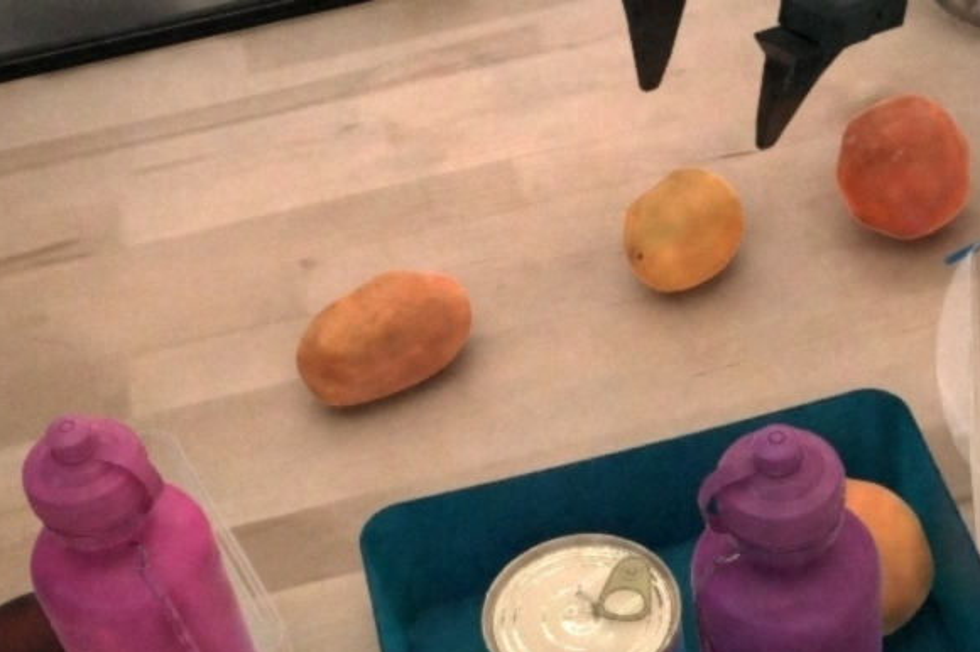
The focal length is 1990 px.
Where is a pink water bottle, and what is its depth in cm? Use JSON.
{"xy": [151, 630], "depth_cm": 77.8}
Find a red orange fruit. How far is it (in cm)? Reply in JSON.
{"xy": [894, 151], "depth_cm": 102.9}
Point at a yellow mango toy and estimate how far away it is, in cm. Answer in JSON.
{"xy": [705, 218], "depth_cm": 103.0}
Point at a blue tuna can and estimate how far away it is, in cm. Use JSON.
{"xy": [571, 644], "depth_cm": 85.0}
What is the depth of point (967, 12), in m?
1.197
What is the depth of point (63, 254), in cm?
113.3
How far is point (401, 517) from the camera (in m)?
0.886
